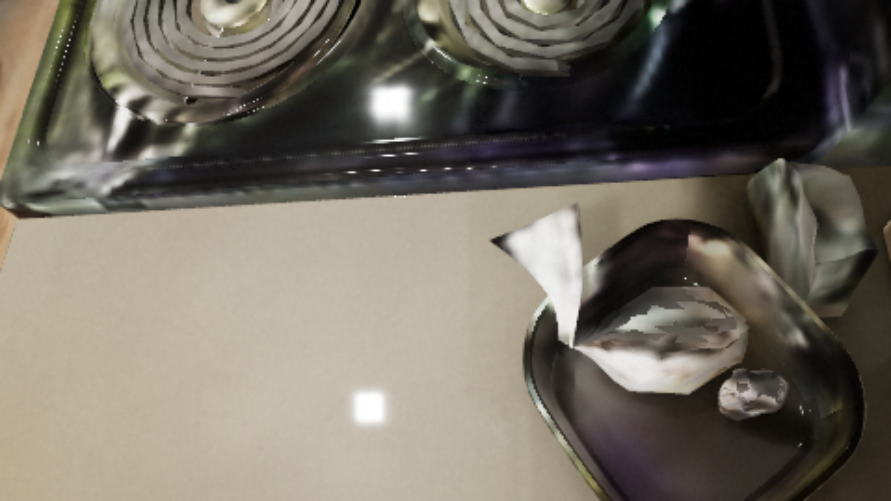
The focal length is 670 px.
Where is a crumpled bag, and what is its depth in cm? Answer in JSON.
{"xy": [804, 235], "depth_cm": 33.5}
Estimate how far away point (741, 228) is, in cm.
39.9
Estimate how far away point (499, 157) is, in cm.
44.2
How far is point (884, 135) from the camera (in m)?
0.387
